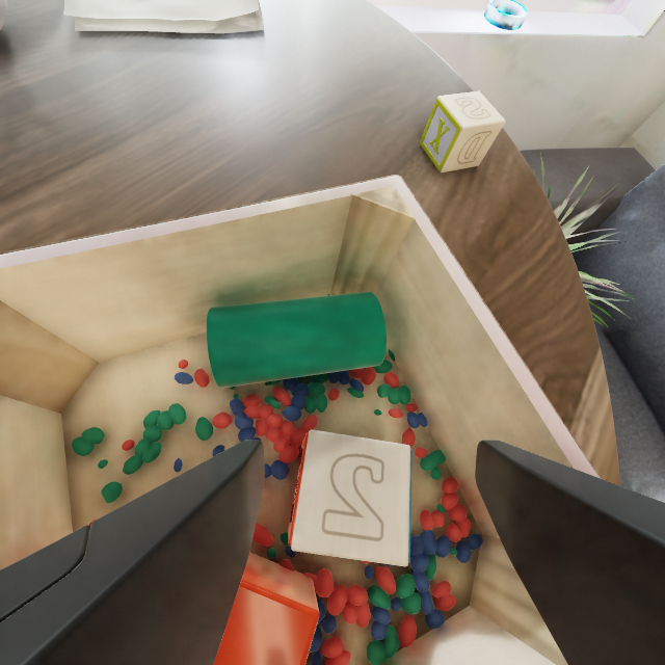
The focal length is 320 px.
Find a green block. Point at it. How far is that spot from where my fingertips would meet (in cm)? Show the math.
Where the fingertips would meet: at (369, 464), depth ≈ 7.1 cm
Green block: at (306, 351), depth ≈ 10.6 cm
Forward = object depth - fingertip depth = 10.6 - 7.1 = 3.5 cm
Right of the fingertips ≈ -1.7 cm
Down from the fingertips ≈ -2.3 cm
Straight-line distance = √(forward² + right² + down²) = √(3.5² + (-1.7)² + (-2.3)²) = 4.5 cm
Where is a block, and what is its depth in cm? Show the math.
Location: (372, 487)
Edge pixels: (295, 489), (411, 505)
Size in the image = √((411 - 295)² + (505 - 489)²) = 117 px
True size ≈ 3.2 cm
Distance = focal length · true size / size in the image = 320 · 3.2 / 117 = 8.8 cm
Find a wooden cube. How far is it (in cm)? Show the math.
Location: (454, 118)
Edge pixels: (431, 114), (488, 149)
Size in the image = √((488 - 431)² + (149 - 114)²) = 67 px
True size ≈ 4.0 cm
Distance = focal length · true size / size in the image = 320 · 4.0 / 67 = 19.1 cm
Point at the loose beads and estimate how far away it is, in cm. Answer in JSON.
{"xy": [406, 630], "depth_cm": 9.6}
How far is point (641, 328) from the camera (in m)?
0.88
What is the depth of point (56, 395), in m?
0.11
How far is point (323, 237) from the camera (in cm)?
10.7
